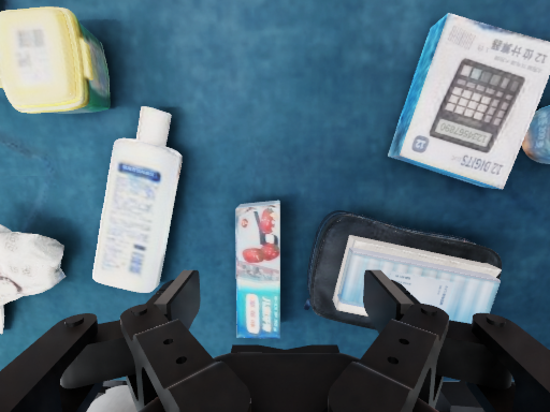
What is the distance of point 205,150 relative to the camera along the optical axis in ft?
1.054

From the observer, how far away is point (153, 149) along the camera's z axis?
0.289m

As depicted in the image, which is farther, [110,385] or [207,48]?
[110,385]

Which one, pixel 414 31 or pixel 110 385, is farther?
pixel 110 385

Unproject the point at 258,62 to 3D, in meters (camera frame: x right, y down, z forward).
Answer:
(-0.019, -0.162, 0.306)

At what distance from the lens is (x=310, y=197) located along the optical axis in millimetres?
328

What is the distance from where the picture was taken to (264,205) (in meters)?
0.294

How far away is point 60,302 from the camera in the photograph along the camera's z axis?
352mm

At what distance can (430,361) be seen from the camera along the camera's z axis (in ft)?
0.223

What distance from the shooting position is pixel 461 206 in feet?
1.074

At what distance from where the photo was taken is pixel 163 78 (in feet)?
1.017

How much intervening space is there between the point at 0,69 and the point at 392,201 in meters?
0.423

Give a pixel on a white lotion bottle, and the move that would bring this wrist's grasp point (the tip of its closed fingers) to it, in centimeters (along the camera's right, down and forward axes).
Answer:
(138, 165), offset (-15.0, -8.5, 14.5)

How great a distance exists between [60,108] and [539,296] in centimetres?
58.8

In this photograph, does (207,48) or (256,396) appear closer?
(256,396)

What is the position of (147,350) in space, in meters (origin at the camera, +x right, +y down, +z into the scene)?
(-0.032, 0.036, 0.068)

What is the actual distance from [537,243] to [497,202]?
74 millimetres

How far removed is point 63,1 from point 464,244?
0.514m

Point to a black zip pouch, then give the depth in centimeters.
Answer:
[320, 278], 30.2 centimeters

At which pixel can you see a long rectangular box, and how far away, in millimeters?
(254,273), 305 millimeters
